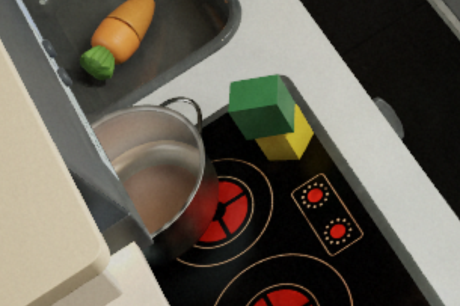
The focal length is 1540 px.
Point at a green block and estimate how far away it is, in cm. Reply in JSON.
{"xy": [264, 116], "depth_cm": 109.9}
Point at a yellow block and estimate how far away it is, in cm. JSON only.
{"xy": [272, 148], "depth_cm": 114.2}
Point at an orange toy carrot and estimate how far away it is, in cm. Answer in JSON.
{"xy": [138, 12], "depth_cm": 133.0}
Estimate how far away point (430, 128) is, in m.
1.82
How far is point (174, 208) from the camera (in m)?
1.16
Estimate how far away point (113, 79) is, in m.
1.33
